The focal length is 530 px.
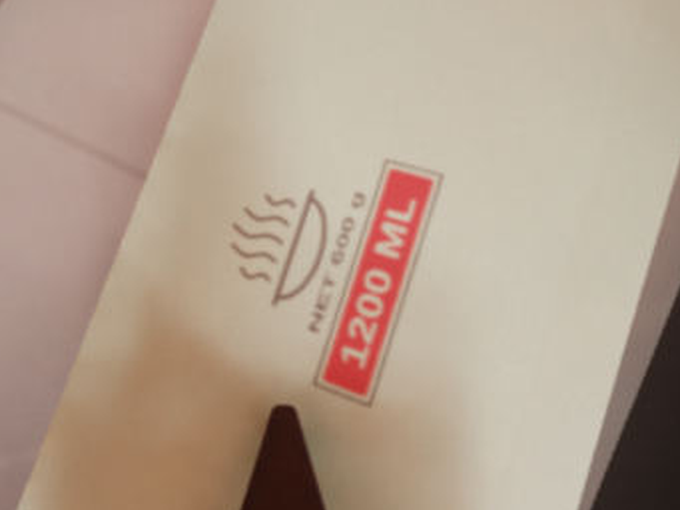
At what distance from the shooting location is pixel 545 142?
0.129 metres

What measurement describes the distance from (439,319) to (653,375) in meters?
0.274

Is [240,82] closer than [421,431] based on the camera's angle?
No

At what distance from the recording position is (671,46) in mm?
127

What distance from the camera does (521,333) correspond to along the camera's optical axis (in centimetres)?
12.4

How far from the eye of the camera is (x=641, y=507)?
11.58 inches

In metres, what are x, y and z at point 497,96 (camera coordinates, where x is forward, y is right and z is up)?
(0.133, 0.037, 0.038)

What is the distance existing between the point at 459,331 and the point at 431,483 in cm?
3.5

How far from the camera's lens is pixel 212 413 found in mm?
127

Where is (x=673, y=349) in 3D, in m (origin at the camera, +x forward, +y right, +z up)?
(0.334, 0.195, -0.056)

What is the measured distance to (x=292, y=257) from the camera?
0.133m

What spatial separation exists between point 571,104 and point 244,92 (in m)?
0.081

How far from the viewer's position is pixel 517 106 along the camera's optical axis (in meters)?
0.132

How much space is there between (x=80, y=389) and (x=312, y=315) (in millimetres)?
64

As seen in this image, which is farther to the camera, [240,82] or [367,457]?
[240,82]

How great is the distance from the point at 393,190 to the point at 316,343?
4.2 centimetres

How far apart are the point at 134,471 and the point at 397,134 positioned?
0.106m

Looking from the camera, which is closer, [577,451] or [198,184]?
[577,451]

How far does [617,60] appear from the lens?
0.129m

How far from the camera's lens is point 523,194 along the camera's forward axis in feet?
0.421

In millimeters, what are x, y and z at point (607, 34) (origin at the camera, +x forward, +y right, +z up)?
(131, 61, 51)
